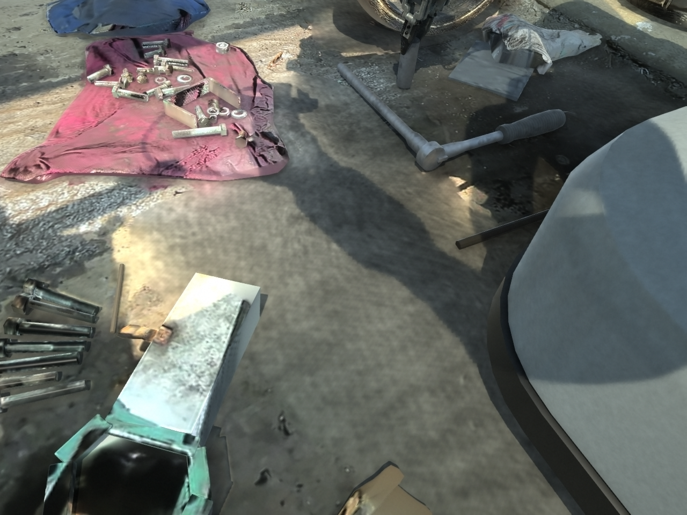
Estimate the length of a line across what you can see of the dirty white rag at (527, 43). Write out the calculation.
True span ≈ 19.0 cm
Endpoints: (482, 33), (575, 55)
Span in pixels = √((575 − 482)² + (55 − 33)²) = 96 px
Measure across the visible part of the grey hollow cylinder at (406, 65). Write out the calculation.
True span ≈ 7.2 cm
Endpoints: (402, 88), (410, 46)
Span in pixels = √((410 − 402)² + (88 − 46)²) = 43 px
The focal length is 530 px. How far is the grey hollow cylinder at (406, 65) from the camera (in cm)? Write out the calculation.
Distance = focal length × true span / span in pixels = 530 × 7.2 / 43 = 88.7 cm
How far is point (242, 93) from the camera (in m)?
0.809
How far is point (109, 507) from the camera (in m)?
0.380
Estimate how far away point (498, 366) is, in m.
0.481
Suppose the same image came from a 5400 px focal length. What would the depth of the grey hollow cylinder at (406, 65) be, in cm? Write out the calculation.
Distance = focal length × true span / span in pixels = 5400 × 7.2 / 43 = 904.2 cm
